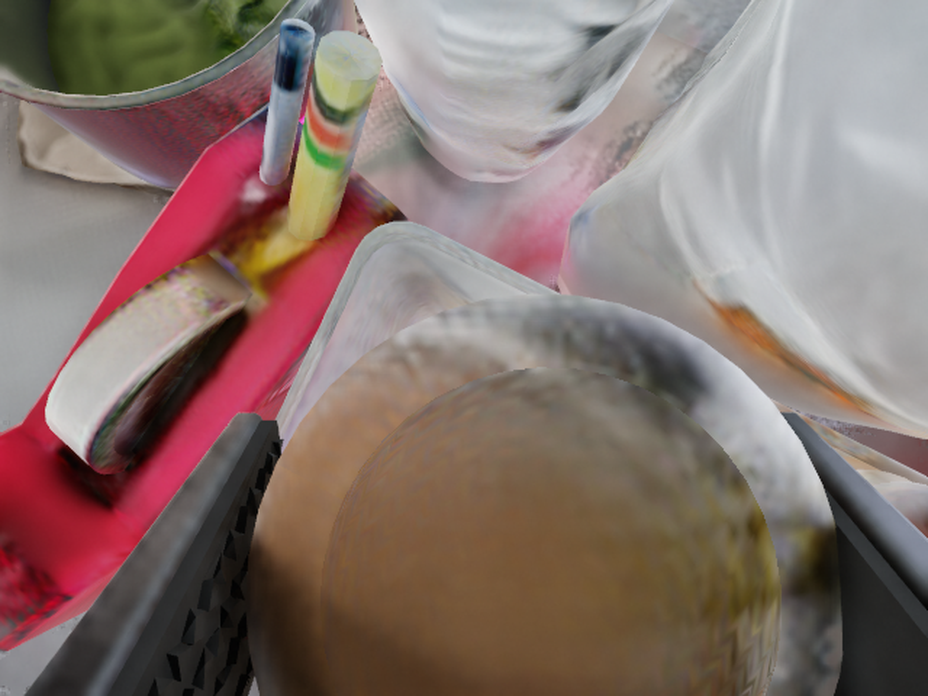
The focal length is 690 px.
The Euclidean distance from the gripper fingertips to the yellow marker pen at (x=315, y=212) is 132 mm.
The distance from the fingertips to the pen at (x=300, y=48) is 137 mm.
